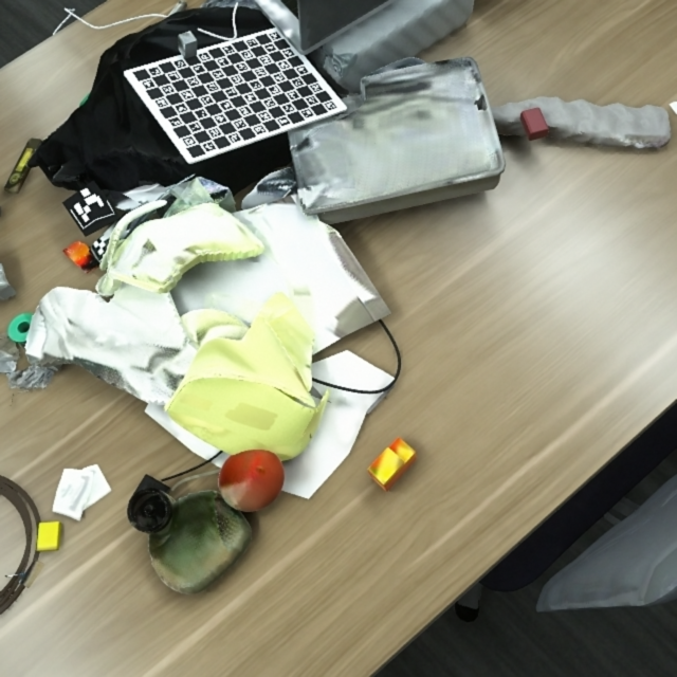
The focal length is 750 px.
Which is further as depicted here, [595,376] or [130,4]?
[130,4]

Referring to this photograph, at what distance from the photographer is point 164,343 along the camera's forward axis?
40.95 inches

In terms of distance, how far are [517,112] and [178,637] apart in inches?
35.01

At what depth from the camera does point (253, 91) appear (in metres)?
1.138

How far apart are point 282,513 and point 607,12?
0.991m

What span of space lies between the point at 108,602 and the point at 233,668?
0.603 feet

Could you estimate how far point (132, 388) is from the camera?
3.432ft

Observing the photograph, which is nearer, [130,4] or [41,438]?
[41,438]

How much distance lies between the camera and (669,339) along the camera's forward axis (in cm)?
101.5

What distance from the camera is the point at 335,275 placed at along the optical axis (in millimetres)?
1069

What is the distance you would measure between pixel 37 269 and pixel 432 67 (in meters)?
0.691

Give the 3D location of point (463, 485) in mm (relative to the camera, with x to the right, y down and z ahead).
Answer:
(161, 188, 964)

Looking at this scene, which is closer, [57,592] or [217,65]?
[57,592]

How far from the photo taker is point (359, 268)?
106.8 centimetres

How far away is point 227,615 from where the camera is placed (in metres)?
0.931

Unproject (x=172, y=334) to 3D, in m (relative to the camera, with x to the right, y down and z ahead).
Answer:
(-0.230, -0.005, 1.042)

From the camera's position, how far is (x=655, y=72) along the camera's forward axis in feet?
3.966
